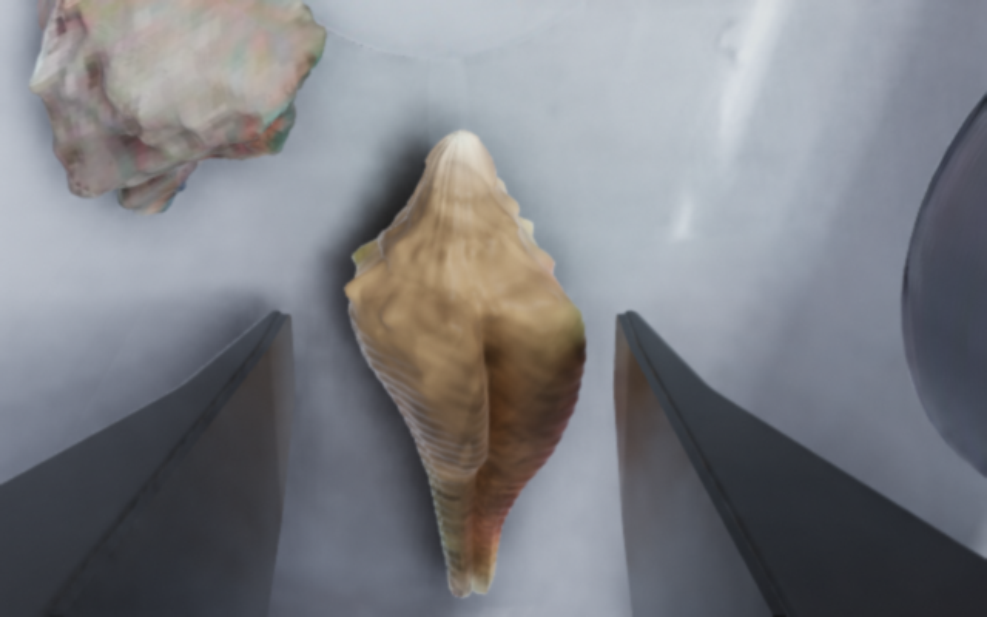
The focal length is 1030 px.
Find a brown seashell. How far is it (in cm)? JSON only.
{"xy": [432, 323], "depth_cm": 12.9}
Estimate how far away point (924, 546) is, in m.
0.08
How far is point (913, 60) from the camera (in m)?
0.14
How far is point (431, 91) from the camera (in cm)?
14.6
